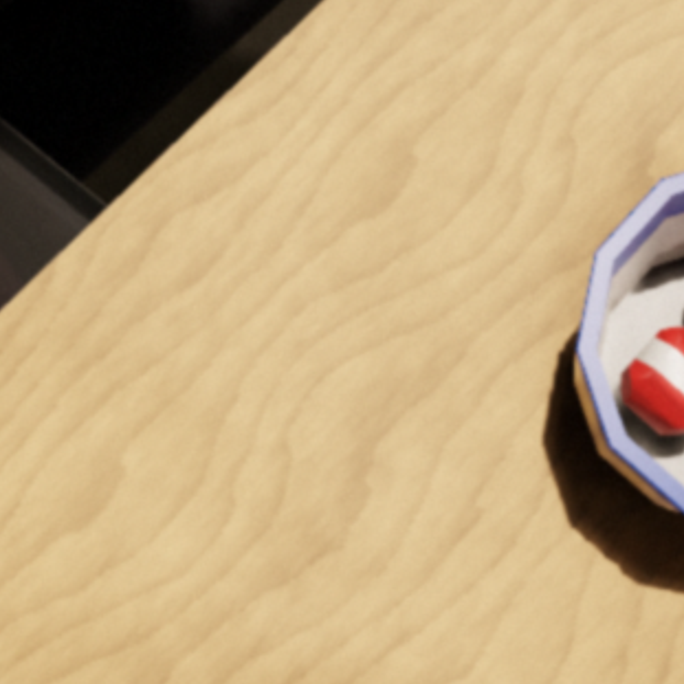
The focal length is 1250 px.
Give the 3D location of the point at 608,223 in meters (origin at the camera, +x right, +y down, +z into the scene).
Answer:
(0.040, -0.018, 0.188)

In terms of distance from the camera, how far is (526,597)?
0.179m

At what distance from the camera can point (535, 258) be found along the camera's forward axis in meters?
0.188

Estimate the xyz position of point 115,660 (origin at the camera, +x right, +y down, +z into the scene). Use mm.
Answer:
(-32, 46, 182)

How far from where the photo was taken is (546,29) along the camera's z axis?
194mm

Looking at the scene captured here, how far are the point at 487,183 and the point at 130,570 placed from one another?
7.8 centimetres

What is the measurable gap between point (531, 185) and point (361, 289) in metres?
0.030

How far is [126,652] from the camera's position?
0.182 m

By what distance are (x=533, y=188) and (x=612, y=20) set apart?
30mm

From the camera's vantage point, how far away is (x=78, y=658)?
182mm

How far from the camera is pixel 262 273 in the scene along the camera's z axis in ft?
0.624

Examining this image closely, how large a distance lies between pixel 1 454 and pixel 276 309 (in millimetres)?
45

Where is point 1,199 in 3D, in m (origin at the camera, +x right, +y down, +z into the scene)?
(-0.103, -0.043, 0.393)

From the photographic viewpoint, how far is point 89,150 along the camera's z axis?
0.540 metres

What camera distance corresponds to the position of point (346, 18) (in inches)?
7.72

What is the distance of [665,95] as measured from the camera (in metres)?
0.190
